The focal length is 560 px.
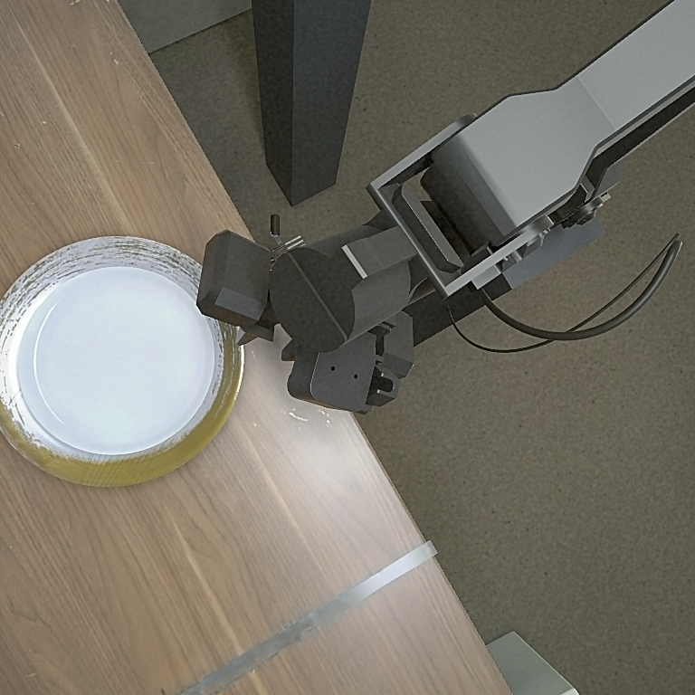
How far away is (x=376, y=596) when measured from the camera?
58.5cm

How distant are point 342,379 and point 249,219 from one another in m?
1.226

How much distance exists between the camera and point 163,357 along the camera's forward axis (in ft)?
1.943

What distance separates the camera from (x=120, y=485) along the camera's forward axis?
1.826 ft

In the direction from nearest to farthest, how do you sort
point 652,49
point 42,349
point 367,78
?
point 652,49 < point 42,349 < point 367,78

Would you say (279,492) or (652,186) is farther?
(652,186)

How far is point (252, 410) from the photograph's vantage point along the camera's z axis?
0.597m

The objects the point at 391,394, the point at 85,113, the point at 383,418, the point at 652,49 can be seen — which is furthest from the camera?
the point at 383,418

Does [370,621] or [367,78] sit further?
[367,78]

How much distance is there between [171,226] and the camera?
0.613 m

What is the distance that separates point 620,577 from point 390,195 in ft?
5.085

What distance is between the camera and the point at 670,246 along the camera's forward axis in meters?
0.509

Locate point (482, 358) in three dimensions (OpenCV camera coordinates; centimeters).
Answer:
(37.2, 3.1, 153.5)

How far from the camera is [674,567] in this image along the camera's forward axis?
1.516 m

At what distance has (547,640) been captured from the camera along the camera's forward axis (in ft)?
4.775

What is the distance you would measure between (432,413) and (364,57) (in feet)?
3.405

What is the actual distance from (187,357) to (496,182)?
0.406m

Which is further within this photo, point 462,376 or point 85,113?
point 462,376

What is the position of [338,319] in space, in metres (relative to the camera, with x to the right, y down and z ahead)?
(-0.004, -0.014, 0.285)

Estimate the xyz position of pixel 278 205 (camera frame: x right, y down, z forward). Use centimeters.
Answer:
(-19.0, -38.9, 153.1)

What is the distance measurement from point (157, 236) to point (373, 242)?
0.400m

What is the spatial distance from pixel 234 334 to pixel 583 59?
5.333 feet

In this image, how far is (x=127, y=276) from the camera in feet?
1.957
